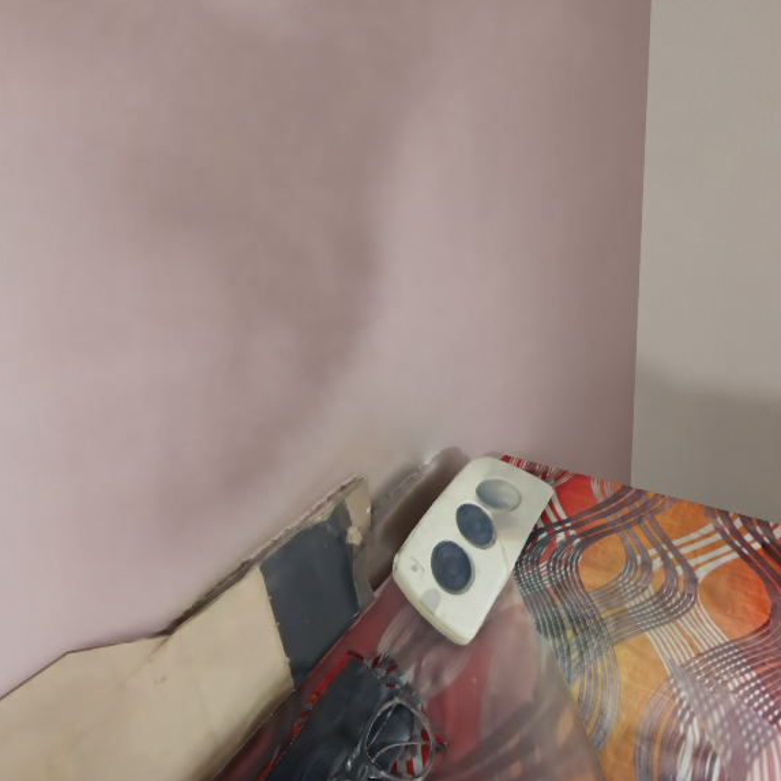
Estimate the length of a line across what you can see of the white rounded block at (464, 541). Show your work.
True size: about 9.7 cm
Endpoints: (422, 517), (512, 569)
Size in pixels = sqrt((512 - 422)^2 + (569 - 517)^2) = 104 px
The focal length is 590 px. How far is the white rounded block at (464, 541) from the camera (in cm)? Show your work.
Depth = focal length * true size / size in pixels = 590 * 9.7 / 104 = 55.0 cm
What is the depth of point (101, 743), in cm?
37.4
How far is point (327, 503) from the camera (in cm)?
53.3
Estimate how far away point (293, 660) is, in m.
0.490
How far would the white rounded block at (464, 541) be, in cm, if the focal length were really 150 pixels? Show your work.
Depth = focal length * true size / size in pixels = 150 * 9.7 / 104 = 14.0 cm
